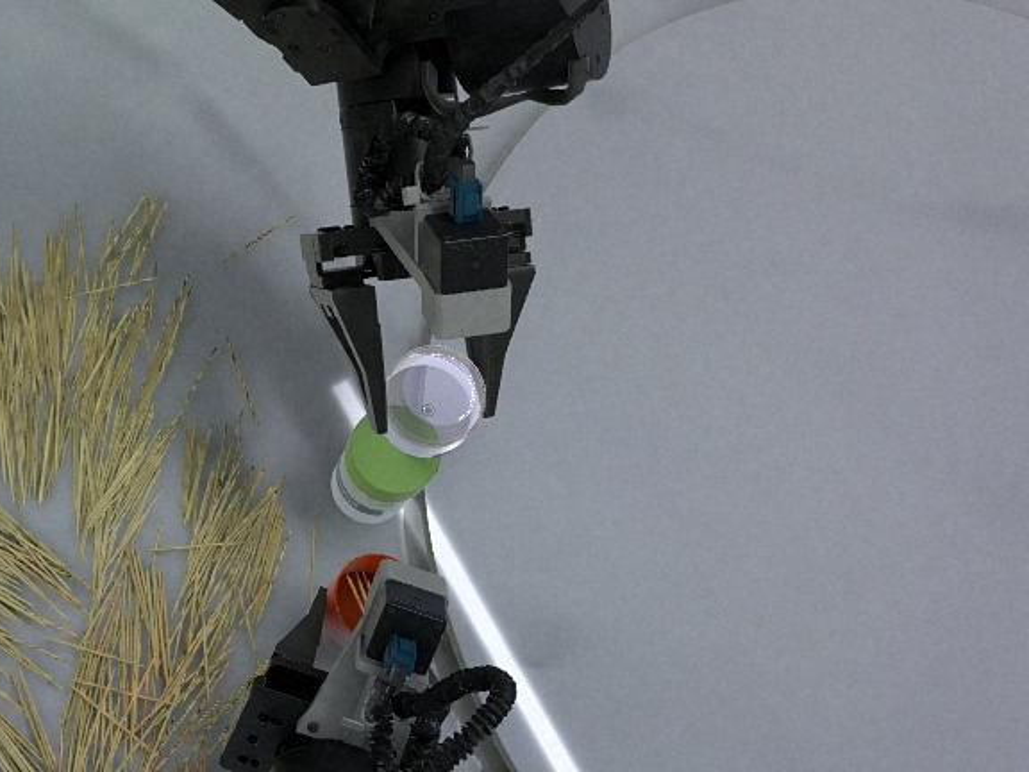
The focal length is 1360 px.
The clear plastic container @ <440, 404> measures 4.7 cm across.
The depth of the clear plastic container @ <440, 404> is 64.9 cm.
